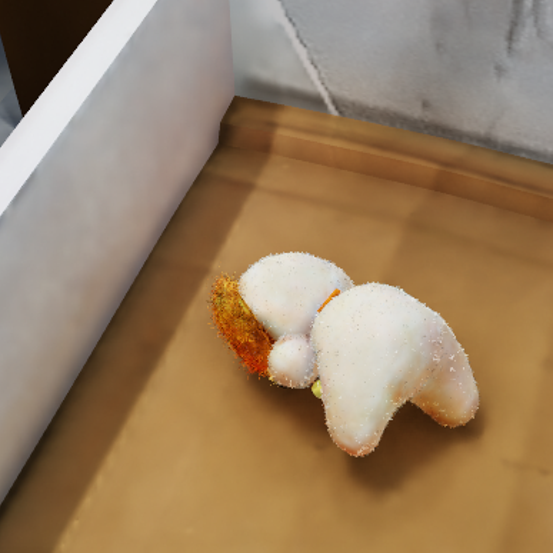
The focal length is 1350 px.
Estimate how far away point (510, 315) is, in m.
0.397
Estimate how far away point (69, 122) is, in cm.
32.7
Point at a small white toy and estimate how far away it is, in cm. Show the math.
Position in the image: (299, 322)
Edge pixels: (251, 266), (444, 425)
Span in pixels = √((444 − 251)² + (425 − 266)²) = 250 px
Actual span ≈ 6.6 cm
Depth = focal length × actual span ÷ span in pixels = 1350 × 6.6 ÷ 250 = 35.6 cm
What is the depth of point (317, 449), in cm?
35.3
